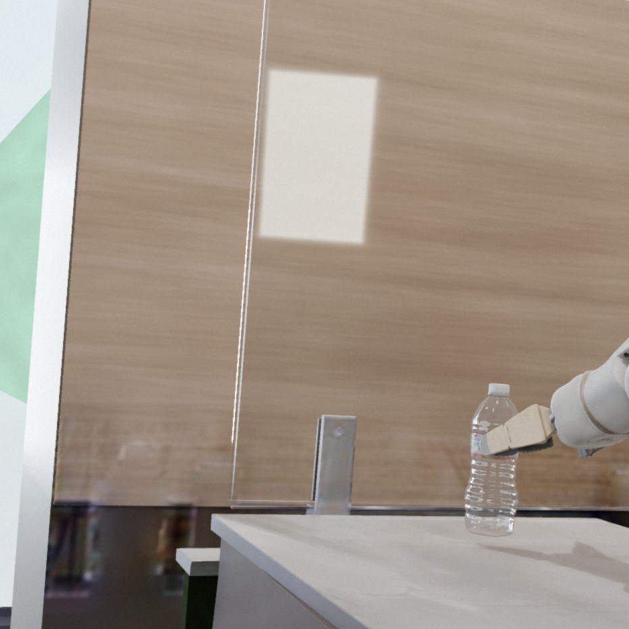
Operator: Point (x=527, y=588): more than 200 centimetres from the lens or not? Reply YES or NO.
Robot: NO
Operator: how far apart point (x=68, y=621) and point (x=56, y=587)
Write numbers in words.
Robot: Six centimetres
Operator: Determine whether point (x=41, y=292) is positioned farther from the camera than point (x=370, y=558). Reply YES or NO.
Robot: YES
Operator: Depth estimate for point (x=227, y=277), please. Write numbers in words.
Robot: One hundred eighty-five centimetres
Operator: What distance separates point (x=56, y=587) from the camera? Write numbers in words.
Robot: One hundred seventy-six centimetres
Operator: Give me the direct distance from point (x=41, y=292) to point (x=527, y=588). Write numbers in words.
Robot: One hundred twenty-seven centimetres
Operator: Say the depth of point (x=68, y=621). Write numbers in words.
Robot: One hundred seventy-seven centimetres
